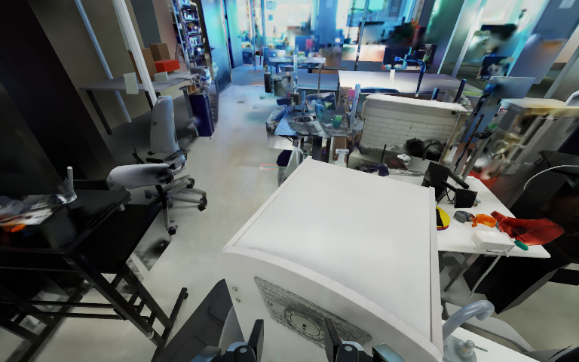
[request] As viewed from the wrist camera, by how much is point (222, 259) above or below the gripper's line?
[reply] Move 3 cm up.
[request] Which direction and how far sideways to align the fingertips with point (275, 192)?
[reply] 3 cm to the left, more or less.
[request] Determine whether the gripper is lined up with point (294, 335) to a tolerance of 3 cm. Write 1 for yes and 0 for no.
[reply] 0
[request] how much do we shift the wrist sideways to center the fingers on point (222, 259)
[reply] 9 cm to the left.
